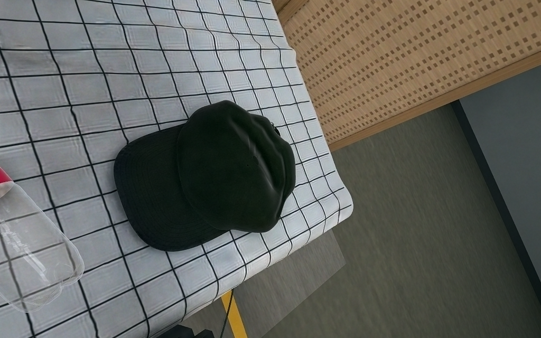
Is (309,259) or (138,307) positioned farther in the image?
(309,259)

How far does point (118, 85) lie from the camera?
0.41 meters

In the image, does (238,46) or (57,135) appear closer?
(57,135)

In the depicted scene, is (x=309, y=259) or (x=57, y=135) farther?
(x=309, y=259)

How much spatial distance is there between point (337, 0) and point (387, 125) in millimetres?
418

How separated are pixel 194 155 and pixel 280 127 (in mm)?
226

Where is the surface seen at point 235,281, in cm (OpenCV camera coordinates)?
(-4.9, 15.9, 43.7)

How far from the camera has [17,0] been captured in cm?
36.8

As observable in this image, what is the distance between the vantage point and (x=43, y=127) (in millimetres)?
348

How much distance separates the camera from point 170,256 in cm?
39.1

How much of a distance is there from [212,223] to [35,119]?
23.5 centimetres

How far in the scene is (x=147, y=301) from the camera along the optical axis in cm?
35.6

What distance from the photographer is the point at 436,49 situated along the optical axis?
2.636ft

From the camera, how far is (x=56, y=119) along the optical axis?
35.7cm

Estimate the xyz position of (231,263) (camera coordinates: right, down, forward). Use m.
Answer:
(-0.054, 0.131, 0.430)

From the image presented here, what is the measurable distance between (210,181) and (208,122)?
92 mm

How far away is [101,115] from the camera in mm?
388
